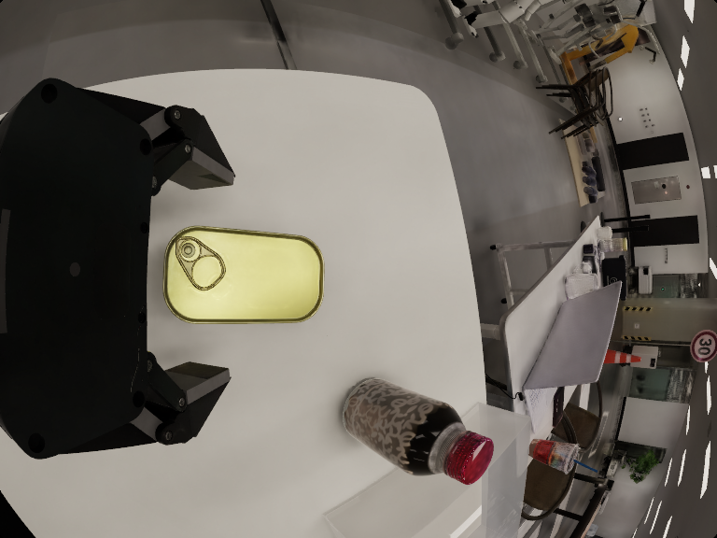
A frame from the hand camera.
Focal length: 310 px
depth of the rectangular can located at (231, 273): 17.3 cm
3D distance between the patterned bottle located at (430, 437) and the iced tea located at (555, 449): 82.8 cm
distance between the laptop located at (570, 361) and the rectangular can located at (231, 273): 75.3 cm
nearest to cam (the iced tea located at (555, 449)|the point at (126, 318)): The point at (126, 318)
